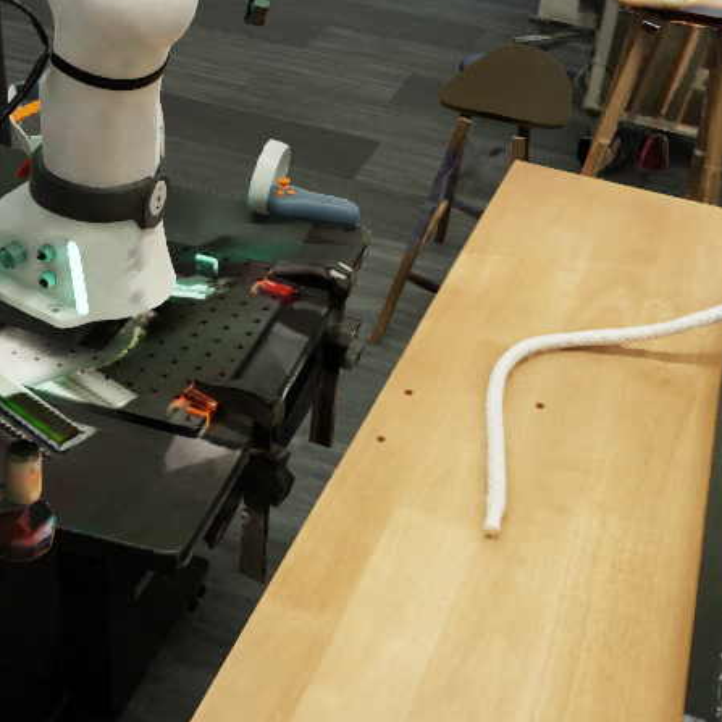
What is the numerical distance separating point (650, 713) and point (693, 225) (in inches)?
30.99

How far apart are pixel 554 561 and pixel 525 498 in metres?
0.078

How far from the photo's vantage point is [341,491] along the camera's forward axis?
106.2 centimetres

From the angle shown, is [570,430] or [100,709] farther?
[100,709]

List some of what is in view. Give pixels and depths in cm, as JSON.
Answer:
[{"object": "white rope", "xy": [524, 348], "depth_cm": 124.3}, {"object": "stool", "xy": [522, 92], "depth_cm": 243.3}, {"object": "hand controller", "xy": [288, 204], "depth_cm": 142.2}]

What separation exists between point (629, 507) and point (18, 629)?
0.915m

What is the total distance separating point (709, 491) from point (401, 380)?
0.327 m

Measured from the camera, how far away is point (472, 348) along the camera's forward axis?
1.260 meters

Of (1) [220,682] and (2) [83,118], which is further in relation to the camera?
(2) [83,118]

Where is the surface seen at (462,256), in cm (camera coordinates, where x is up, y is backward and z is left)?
(12.5, -141.0, -12.1)

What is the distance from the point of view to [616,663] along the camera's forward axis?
0.936 m

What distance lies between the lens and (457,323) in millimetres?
1294

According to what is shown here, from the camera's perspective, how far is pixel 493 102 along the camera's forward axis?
2381mm

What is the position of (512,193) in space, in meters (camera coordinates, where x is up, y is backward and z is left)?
(0.220, -1.548, -0.199)

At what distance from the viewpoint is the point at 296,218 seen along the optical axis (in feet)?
4.703

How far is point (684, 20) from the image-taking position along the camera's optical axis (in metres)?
2.199

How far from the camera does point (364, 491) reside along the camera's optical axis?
41.94 inches
